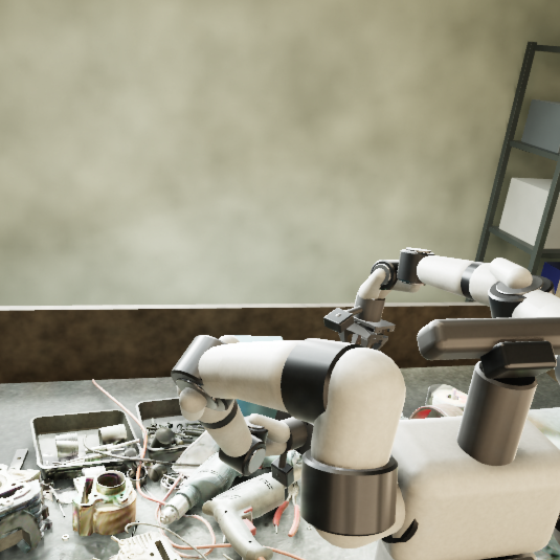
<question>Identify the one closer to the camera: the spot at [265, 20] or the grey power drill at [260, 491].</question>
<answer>Pretty sure it's the grey power drill at [260, 491].</answer>
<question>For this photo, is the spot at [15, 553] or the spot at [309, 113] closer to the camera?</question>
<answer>The spot at [15, 553] is the nearer one.</answer>
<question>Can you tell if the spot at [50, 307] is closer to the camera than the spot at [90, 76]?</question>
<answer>Yes.</answer>
